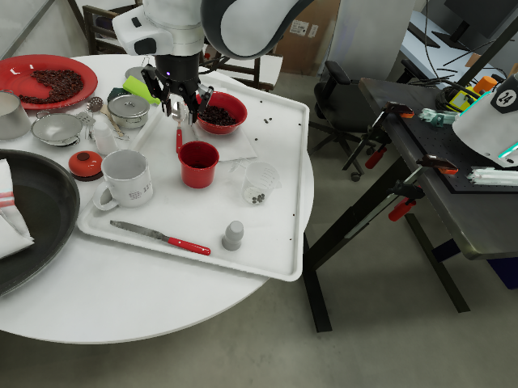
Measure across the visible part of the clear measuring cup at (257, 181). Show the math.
True size ≈ 11.6 cm
Endpoints: (238, 159), (269, 195)
Size in pixels = √((269 - 238)² + (195 - 159)²) = 48 px
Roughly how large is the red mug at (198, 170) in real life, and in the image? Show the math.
True size ≈ 11.3 cm
Endpoints: (198, 140), (198, 188)
Size in pixels = 188 - 140 = 48 px
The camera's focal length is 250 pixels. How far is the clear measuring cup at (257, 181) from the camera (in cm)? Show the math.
Depth = focal length × true size / size in pixels = 250 × 11.6 / 48 = 60.4 cm
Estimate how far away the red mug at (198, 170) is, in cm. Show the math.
Depth = focal length × true size / size in pixels = 250 × 11.3 / 48 = 58.9 cm
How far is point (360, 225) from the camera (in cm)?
75.2
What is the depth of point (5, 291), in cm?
35.6
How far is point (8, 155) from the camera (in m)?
0.492
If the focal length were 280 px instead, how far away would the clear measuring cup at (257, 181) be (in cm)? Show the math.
Depth = focal length × true size / size in pixels = 280 × 11.6 / 48 = 67.7 cm
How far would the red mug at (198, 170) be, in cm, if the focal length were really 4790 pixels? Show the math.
Depth = focal length × true size / size in pixels = 4790 × 11.3 / 48 = 1127.6 cm
